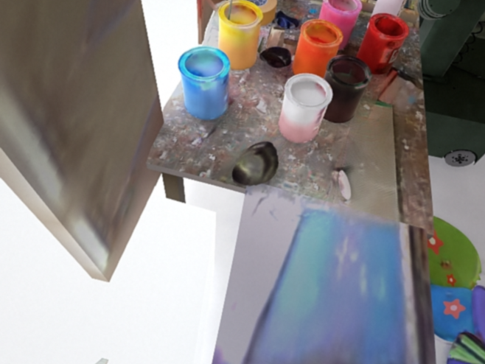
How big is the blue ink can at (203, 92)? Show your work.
Physical size ~ 17.8 cm
Opposite edges: (203, 45), (203, 119)
Size in pixels = 119 - 45 = 74 px
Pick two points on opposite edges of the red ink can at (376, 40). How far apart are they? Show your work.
Physical size ~ 10.8 cm
Opposite edges: (364, 34), (398, 52)
Size in pixels = sqrt((398 - 364)**2 + (52 - 34)**2) = 38 px
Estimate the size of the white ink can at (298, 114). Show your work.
Physical size ~ 17.2 cm
Opposite edges: (288, 139), (315, 75)
Size in pixels = sqrt((315 - 288)**2 + (139 - 75)**2) = 69 px
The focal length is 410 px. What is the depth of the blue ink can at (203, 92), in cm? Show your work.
Depth = focal length * physical size / size in pixels = 410 * 17.8 / 74 = 98.6 cm
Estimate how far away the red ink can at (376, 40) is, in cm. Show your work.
Depth = focal length * physical size / size in pixels = 410 * 10.8 / 38 = 116.5 cm
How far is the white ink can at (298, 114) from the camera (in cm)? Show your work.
Depth = focal length * physical size / size in pixels = 410 * 17.2 / 69 = 102.2 cm
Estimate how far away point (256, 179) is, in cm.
92.8
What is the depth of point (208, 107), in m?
1.003
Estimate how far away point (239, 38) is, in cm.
106.5
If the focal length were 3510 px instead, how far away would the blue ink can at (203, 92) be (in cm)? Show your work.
Depth = focal length * physical size / size in pixels = 3510 * 17.8 / 74 = 844.3 cm
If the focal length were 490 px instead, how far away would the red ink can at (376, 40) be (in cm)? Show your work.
Depth = focal length * physical size / size in pixels = 490 * 10.8 / 38 = 139.3 cm
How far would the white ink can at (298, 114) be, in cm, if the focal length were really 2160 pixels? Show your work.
Depth = focal length * physical size / size in pixels = 2160 * 17.2 / 69 = 538.4 cm
